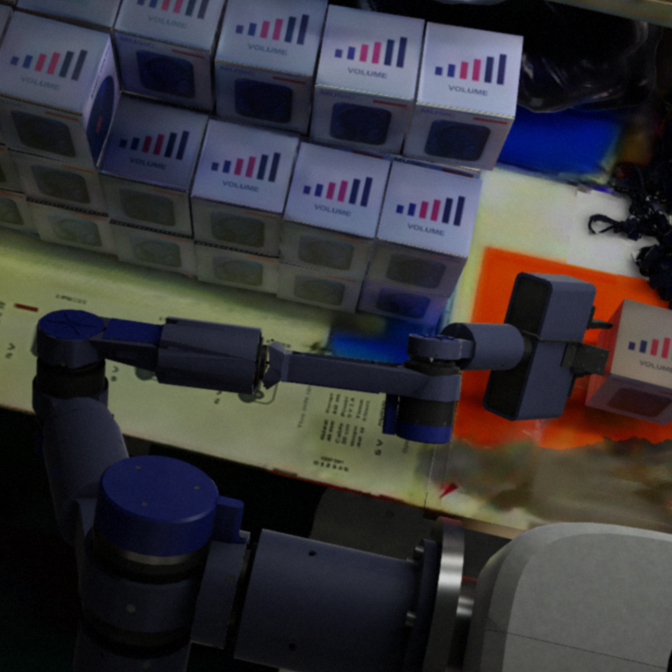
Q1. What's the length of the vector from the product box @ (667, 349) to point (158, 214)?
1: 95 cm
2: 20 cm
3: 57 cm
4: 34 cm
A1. 3

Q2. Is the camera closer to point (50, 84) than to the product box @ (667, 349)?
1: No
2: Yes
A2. 2

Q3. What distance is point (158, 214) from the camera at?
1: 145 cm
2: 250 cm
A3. 1

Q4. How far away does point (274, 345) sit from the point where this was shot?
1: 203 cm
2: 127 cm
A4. 2

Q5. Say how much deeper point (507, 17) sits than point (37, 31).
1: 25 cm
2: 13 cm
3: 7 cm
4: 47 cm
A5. 1

